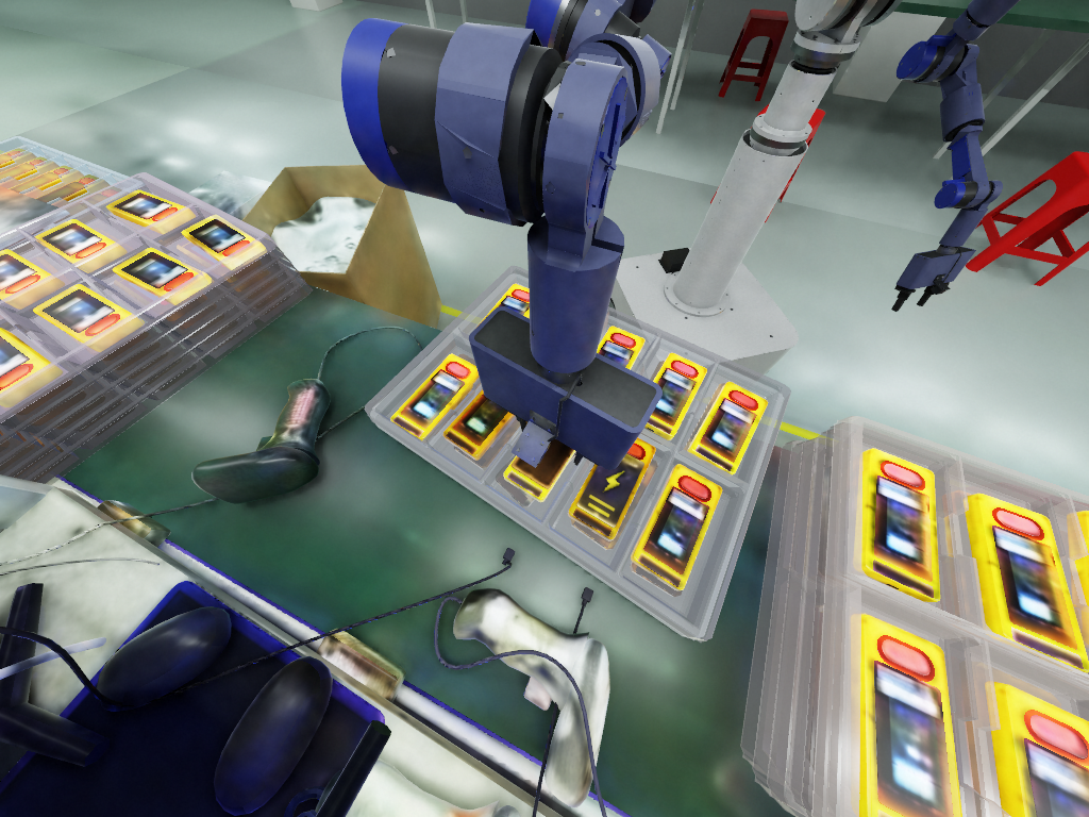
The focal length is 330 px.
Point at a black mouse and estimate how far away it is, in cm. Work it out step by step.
Position in the image: (176, 651)
Endpoints: (148, 629), (178, 687)
Apparent size = sqrt((178 - 148)^2 + (687 - 629)^2) = 65 px
Actual size ≈ 5.7 cm
Distance = focal length * actual size / apparent size = 330 * 5.7 / 65 = 28.9 cm
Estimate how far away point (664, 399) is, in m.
0.447
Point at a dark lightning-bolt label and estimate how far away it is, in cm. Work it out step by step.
Position in the image: (609, 495)
Endpoints: (592, 476), (629, 495)
Apparent size = sqrt((629 - 592)^2 + (495 - 476)^2) = 42 px
Actual size ≈ 4.8 cm
Distance = focal length * actual size / apparent size = 330 * 4.8 / 42 = 37.7 cm
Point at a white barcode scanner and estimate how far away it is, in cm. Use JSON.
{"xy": [499, 631], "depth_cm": 31.5}
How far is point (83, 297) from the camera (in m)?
0.437
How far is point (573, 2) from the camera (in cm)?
31.1
